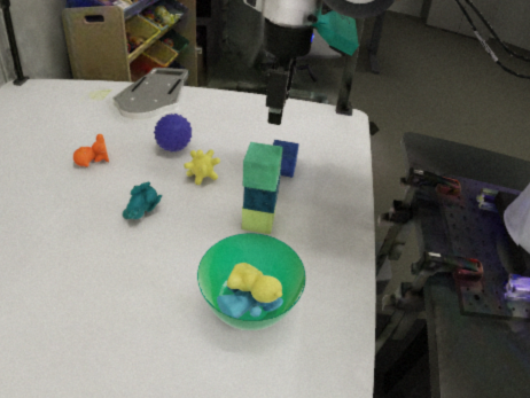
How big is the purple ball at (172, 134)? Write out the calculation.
Actual size: about 8.2 cm
Endpoints: (172, 113), (172, 151)
Size in the image = 151 - 113 = 38 px
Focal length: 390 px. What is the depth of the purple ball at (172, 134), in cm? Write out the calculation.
Distance from the camera = focal length * actual size / size in the image = 390 * 8.2 / 38 = 84.2 cm
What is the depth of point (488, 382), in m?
0.412
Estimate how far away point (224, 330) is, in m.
0.567
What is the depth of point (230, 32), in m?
2.084
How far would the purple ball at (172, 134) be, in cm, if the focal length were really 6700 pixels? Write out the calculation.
Distance from the camera = focal length * actual size / size in the image = 6700 * 8.2 / 38 = 1445.8 cm
